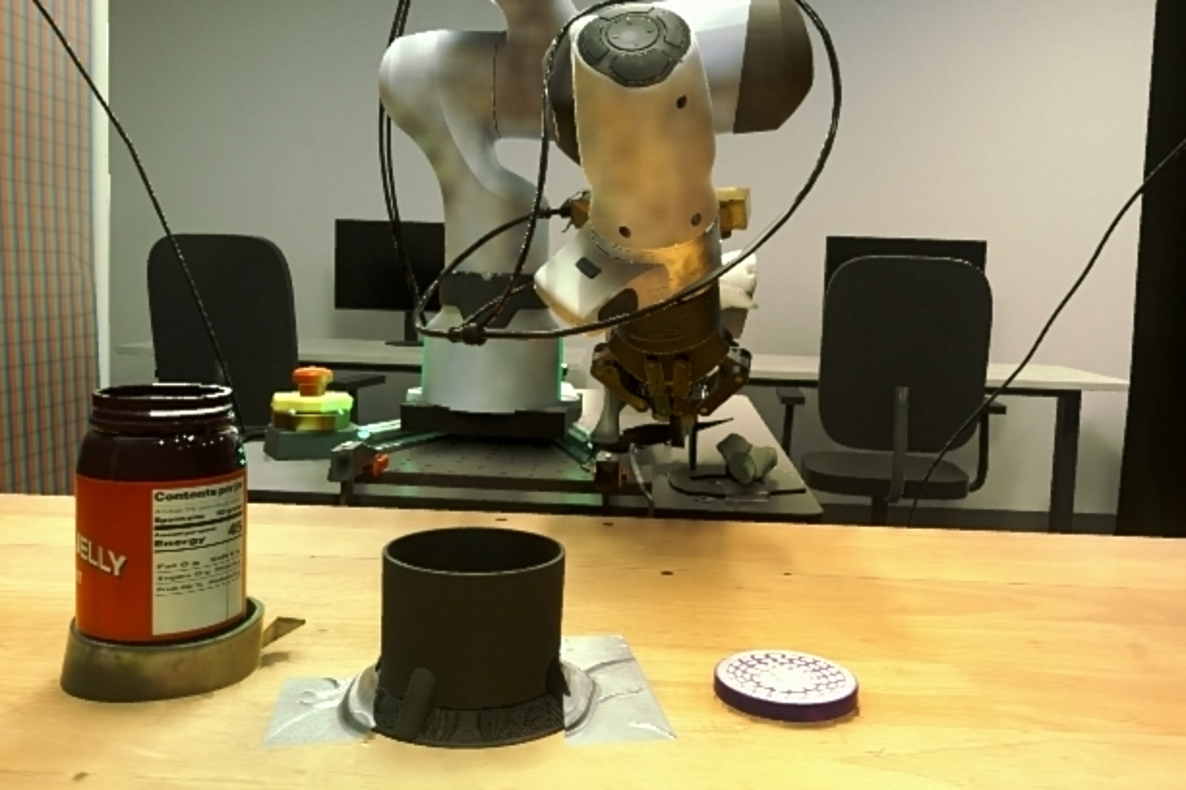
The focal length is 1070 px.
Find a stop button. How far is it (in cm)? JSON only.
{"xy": [322, 421], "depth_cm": 110.3}
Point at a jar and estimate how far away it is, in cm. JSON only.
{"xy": [142, 455], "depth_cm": 45.3}
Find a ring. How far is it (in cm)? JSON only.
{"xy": [155, 672], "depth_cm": 45.7}
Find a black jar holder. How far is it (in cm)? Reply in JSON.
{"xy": [505, 587], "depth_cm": 43.5}
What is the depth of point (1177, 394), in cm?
108.3
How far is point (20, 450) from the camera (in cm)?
162.0
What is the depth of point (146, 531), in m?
0.454
